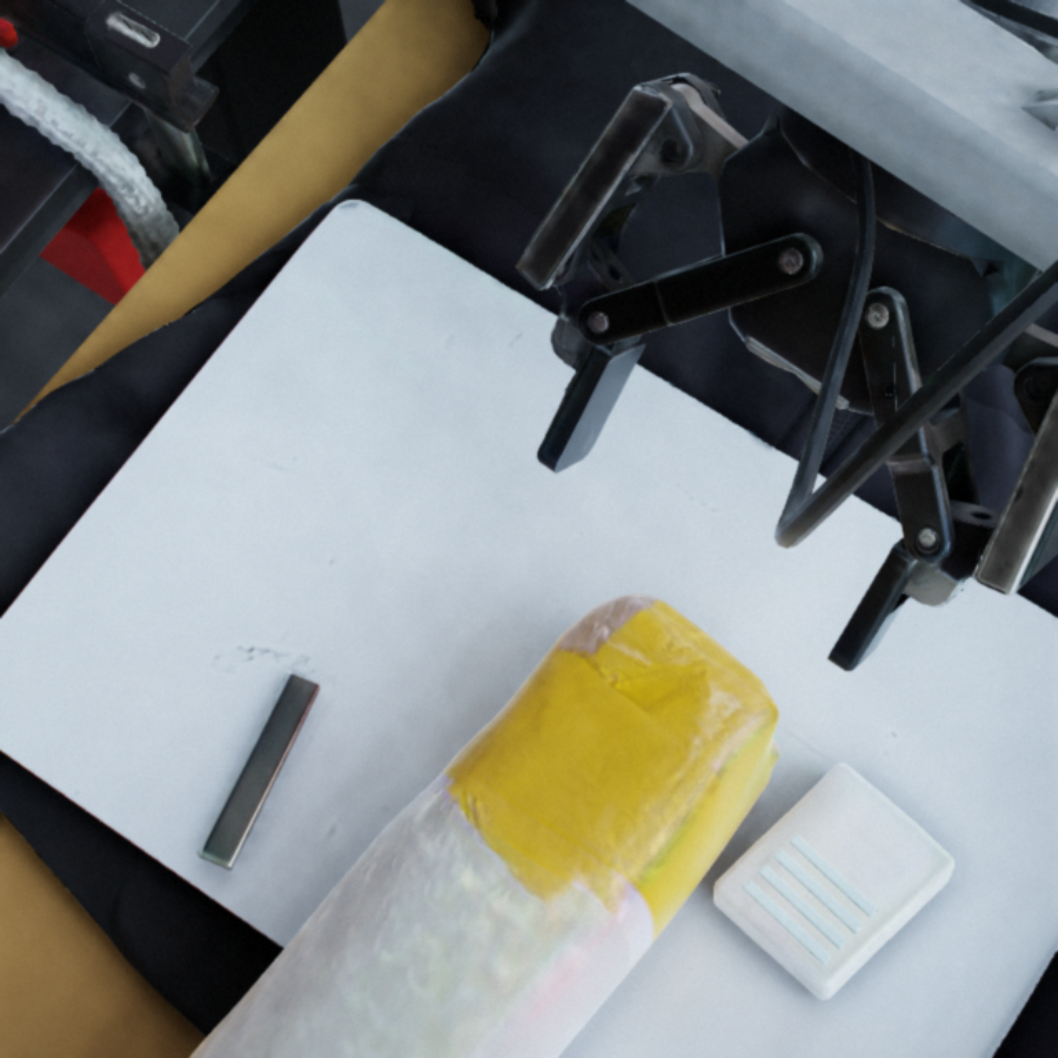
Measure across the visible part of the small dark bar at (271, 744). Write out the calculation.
Real size: about 5.9 cm
Edges: (213, 863), (305, 677)
Apparent size = sqrt((305 - 213)^2 + (863 - 677)^2) = 208 px
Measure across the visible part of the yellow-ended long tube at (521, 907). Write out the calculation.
Real size: about 7.1 cm
Edges: (405, 808), (615, 987)
Apparent size = sqrt((615 - 405)^2 + (987 - 808)^2) = 276 px
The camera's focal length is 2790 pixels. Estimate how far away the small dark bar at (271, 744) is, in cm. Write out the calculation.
Distance from the camera = focal length * real size / apparent size = 2790 * 5.9 / 208 = 79.1 cm
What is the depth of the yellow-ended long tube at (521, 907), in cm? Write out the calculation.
Distance from the camera = focal length * real size / apparent size = 2790 * 7.1 / 276 = 71.8 cm
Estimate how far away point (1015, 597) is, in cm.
79.4
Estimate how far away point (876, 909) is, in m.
0.74
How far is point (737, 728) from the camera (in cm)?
72.1
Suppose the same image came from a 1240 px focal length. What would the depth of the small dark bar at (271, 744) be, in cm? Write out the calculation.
Distance from the camera = focal length * real size / apparent size = 1240 * 5.9 / 208 = 35.2 cm
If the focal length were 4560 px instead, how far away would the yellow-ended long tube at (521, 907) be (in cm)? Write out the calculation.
Distance from the camera = focal length * real size / apparent size = 4560 * 7.1 / 276 = 117.3 cm
